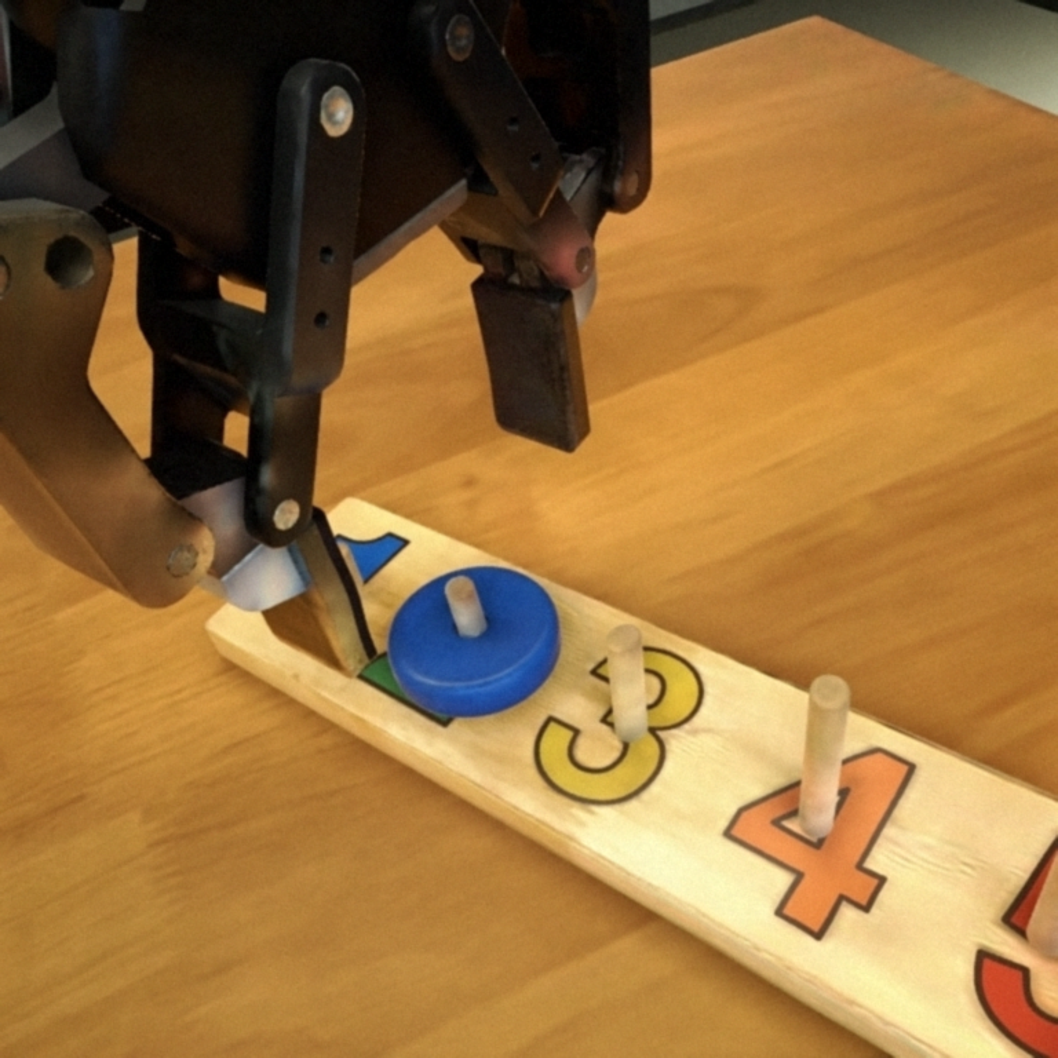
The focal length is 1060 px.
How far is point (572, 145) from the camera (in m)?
0.217
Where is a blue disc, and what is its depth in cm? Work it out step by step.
Position in the image: (420, 649)
Edges: (392, 669), (557, 614)
Span in the image = √((557 - 392)² + (669 - 614)²) = 174 px
Actual span ≈ 3.7 cm
Distance from the camera = focal length × actual span / span in the image = 1060 × 3.7 / 174 = 22.5 cm
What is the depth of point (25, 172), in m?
0.120
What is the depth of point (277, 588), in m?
0.171
